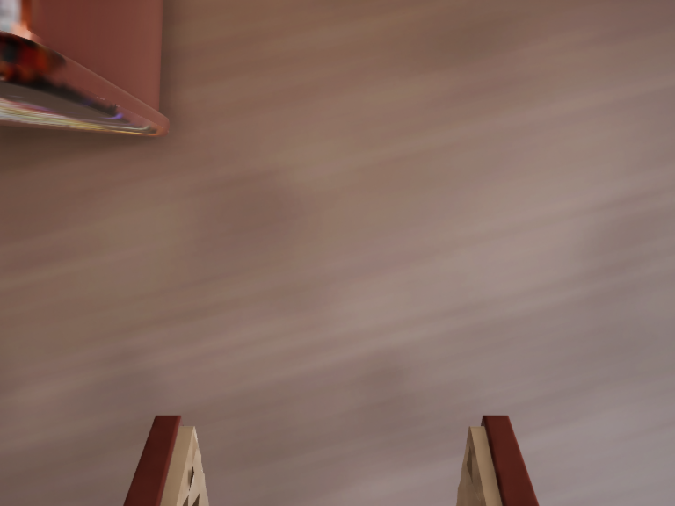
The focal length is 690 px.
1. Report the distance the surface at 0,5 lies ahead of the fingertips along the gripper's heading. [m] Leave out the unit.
0.027
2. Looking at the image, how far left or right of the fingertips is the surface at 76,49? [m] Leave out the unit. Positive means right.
-0.042
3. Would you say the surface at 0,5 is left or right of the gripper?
left
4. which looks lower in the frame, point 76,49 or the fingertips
The fingertips
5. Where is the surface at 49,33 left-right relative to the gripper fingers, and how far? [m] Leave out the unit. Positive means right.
-0.042
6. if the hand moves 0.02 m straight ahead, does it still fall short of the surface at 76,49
Yep
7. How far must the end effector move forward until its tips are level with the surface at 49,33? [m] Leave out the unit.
0.037
